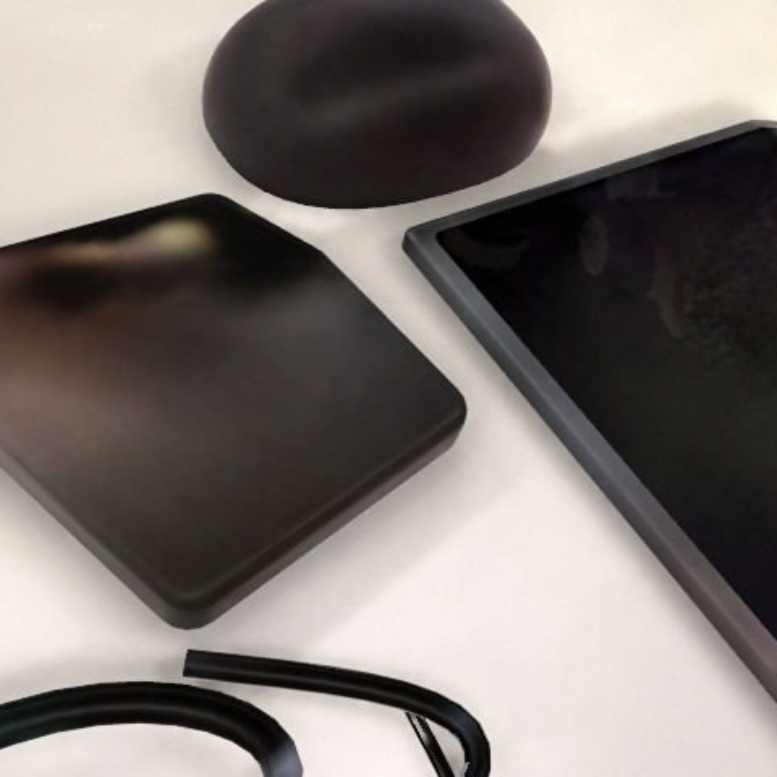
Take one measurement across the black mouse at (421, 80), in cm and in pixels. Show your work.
Physical size ≈ 10.8 cm
Edges: (202, 117), (546, 60)
Size in pixels = √((546 - 202)² + (117 - 60)²) = 349 px
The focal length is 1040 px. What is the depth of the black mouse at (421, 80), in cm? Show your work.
Depth = focal length · physical size / size in pixels = 1040 · 10.8 / 349 = 32.2 cm
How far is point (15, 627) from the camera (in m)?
0.206
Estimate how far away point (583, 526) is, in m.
0.255
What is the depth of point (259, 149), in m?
0.292
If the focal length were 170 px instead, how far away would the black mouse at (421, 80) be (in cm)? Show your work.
Depth = focal length · physical size / size in pixels = 170 · 10.8 / 349 = 5.3 cm
